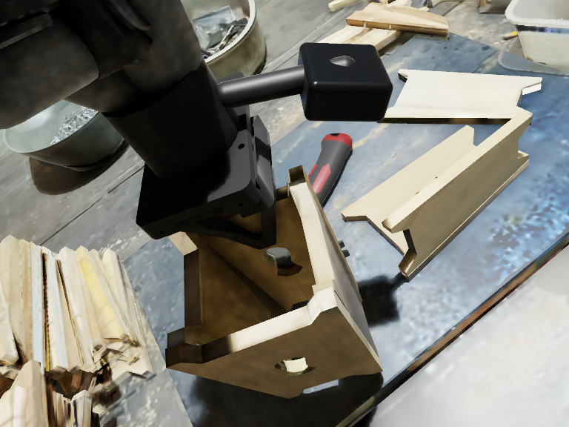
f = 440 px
<question>From where the camera stands, is point <434, 304> or the pale wooden side panel seen at <429, 93> closer?</question>
<answer>point <434, 304></answer>
<question>From where the camera stands, is the tan keyhole panel seen at <414, 221> or the wooden box seen at <221, 312> closer?</question>
<answer>wooden box</answer>
<question>From where the camera stands, is point <504, 282> or point <117, 104> closer?</question>
<answer>point <117, 104></answer>
<question>From where the camera stands, is point <135, 91> or point <508, 210> closer?</question>
<answer>point <135, 91></answer>
